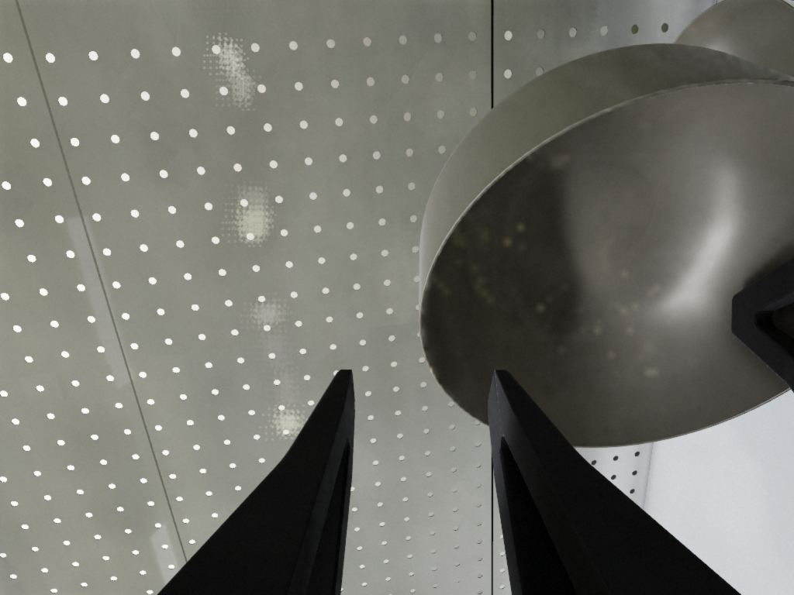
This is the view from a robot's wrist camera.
**Question:** lateral delta fingertips to the spot at (481, 355)
**Answer:** Right: 2.7 centimetres.

**Question:** how far in front of the tool tip is the spot at (636, 200), along the approach
**Answer:** 8.1 centimetres.

**Question:** Estimate the straight-line distance from the gripper tips to the spot at (762, 296).
**Answer:** 11.8 centimetres.

**Question:** Distance of the spot at (481, 355) from the lens?
**Answer:** 18.5 centimetres.

**Question:** sideways move needed to align with the spot at (636, 200)?
**Answer:** Right: 8.2 centimetres.

